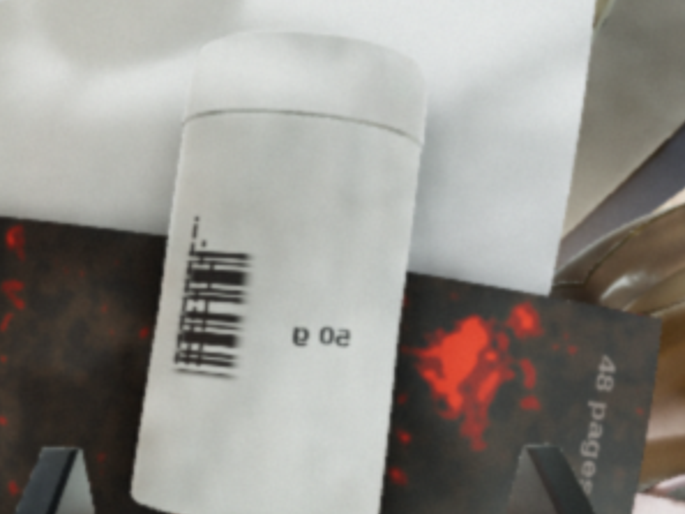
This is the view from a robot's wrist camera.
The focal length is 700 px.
**Question:** Distance of the white cylindrical container located at (296, 300) from the lens?
**Answer:** 5.7 inches.

**Question:** Identify whichever of point (351, 1) and point (185, 305) lies farther from the camera.
**Answer:** Point (351, 1).

**Question:** So how far is the white cylindrical container located at (296, 300) from point (580, 383)?
**Answer:** 3.0 inches.

**Question:** Quick check: how far is point (190, 505) from point (503, 360)?
**Answer:** 3.3 inches.

**Question:** how far between point (351, 1) and point (185, 305)
**Answer:** 4.2 inches.

**Question:** which is nearer, point (580, 383) or point (190, 505)
**Answer:** Point (190, 505).

**Question:** Let me know the depth of point (503, 360).
**Answer:** 6.7 inches.

**Question:** I need the actual distance from point (416, 478) to point (381, 305), not the on-screen one.
**Answer:** 1.9 inches.

